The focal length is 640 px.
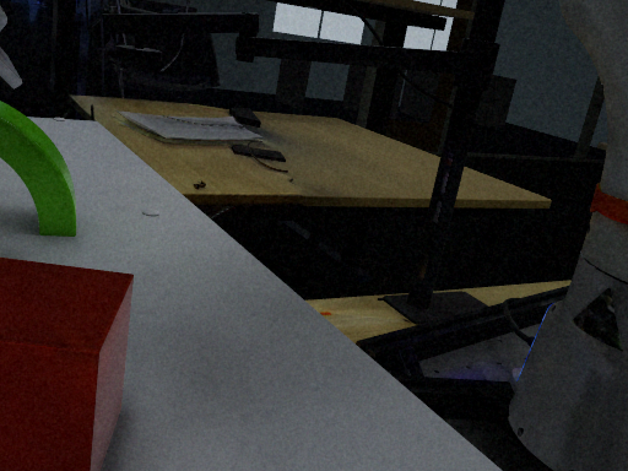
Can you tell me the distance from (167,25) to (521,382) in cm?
59.5

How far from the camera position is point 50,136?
581mm

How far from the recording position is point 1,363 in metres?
0.157

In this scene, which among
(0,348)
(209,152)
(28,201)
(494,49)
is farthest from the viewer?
(209,152)

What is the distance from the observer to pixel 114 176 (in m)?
0.494

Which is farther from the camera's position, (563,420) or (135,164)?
(135,164)

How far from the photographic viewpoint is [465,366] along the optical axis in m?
0.651

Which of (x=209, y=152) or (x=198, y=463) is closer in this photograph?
(x=198, y=463)

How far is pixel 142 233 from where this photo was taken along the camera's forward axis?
0.386m

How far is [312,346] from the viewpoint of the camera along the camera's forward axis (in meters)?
0.290

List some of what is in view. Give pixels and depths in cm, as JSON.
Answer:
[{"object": "red cube block", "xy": [45, 415], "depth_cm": 16.3}, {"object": "papers", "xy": [222, 133], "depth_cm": 174.1}]

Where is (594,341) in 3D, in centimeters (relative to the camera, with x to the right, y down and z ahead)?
(18.8, 7.1, 44.2)

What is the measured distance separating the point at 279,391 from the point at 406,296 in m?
0.575

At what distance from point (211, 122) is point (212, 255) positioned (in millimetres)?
1525

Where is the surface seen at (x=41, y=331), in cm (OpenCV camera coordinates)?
(-7.0, 2.5, 16.2)

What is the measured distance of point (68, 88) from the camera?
2.013 m

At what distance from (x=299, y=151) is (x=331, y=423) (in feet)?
4.889

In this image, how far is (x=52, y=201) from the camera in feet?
1.148
